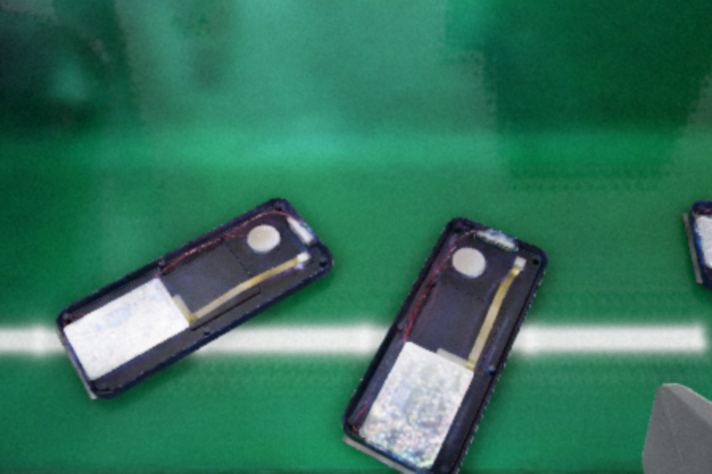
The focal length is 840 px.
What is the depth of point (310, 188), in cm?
47.9
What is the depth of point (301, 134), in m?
0.507
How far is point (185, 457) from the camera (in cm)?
37.7
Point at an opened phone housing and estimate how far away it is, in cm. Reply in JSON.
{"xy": [488, 279], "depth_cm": 43.0}
